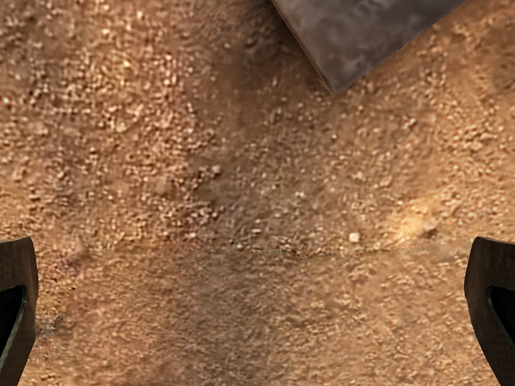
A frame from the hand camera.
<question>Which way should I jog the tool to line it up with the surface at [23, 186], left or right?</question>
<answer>Left</answer>
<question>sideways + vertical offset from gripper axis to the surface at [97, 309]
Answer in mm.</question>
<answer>Left: 82 mm; down: 129 mm</answer>
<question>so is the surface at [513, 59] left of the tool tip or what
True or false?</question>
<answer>False</answer>
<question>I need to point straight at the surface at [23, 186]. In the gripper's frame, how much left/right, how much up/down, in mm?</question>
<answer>Left: 121 mm; down: 42 mm</answer>
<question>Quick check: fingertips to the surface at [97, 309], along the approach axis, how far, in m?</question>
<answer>About 0.177 m</answer>
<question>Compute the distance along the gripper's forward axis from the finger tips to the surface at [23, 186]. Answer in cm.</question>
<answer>About 17.8 cm</answer>
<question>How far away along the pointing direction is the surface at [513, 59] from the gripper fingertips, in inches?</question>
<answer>About 6.8 in</answer>
